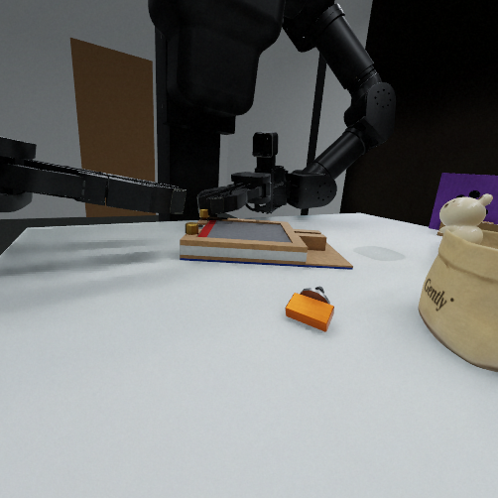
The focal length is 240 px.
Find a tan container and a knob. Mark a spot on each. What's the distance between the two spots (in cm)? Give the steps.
Tan container: at (464, 304), depth ≈ 15.1 cm
Knob: at (312, 300), depth ≈ 18.2 cm
Difference across the image ≈ 8.8 cm
Depth difference = 18.2 - 15.1 = 3.1 cm
Distance = √(difference across the image² + depth difference²) = √(8.8² + 3.1²) = 9.3 cm
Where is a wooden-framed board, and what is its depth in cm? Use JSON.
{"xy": [303, 245], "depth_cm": 28.6}
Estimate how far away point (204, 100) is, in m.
0.518
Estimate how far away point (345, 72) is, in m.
0.614
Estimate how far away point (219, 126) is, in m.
0.661
